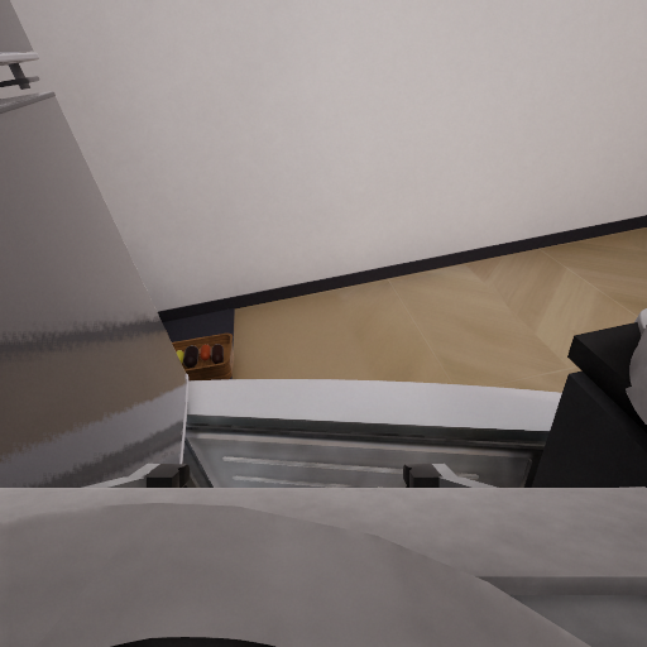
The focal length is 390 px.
* **tool-frame up/down offset to the point at (147,307):** up by 9 centimeters
* **gripper advance needed to reach the point at (535,429):** 31 centimeters
* **the point at (113,401) from fingertips, gripper axes:** left by 17 centimeters, up by 0 centimeters, forward by 18 centimeters
* **lateral correction for the point at (535,429):** right
